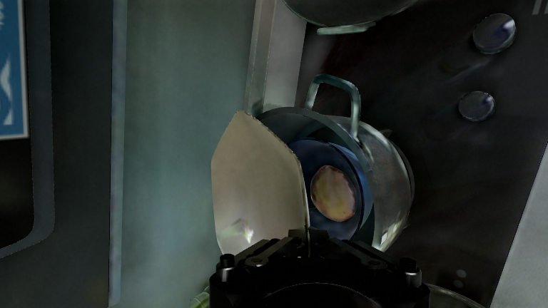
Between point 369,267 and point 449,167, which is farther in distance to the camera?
point 449,167

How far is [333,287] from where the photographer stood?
0.088m

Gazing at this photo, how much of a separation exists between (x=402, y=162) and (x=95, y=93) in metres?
0.415

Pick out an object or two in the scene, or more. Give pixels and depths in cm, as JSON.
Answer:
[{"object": "round flat dough", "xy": [342, 192], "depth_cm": 42.1}, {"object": "gas knob", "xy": [494, 38], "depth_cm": 34.4}]

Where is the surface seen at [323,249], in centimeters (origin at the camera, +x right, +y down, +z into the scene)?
(2.8, 5.5, 15.5)

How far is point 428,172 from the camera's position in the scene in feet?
1.410

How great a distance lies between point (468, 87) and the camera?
390 millimetres

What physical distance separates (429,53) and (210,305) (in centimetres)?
46.0

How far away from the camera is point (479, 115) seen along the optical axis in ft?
1.177

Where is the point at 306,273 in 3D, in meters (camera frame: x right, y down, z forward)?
(0.015, 0.054, 0.124)

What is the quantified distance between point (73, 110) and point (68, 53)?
64 millimetres

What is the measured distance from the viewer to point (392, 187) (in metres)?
0.318

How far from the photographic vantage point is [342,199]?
1.385 ft

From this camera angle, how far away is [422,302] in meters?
0.105

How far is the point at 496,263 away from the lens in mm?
382

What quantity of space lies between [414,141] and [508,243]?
18.4 centimetres

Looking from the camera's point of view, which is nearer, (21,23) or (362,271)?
(362,271)

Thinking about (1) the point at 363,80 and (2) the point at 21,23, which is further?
(1) the point at 363,80
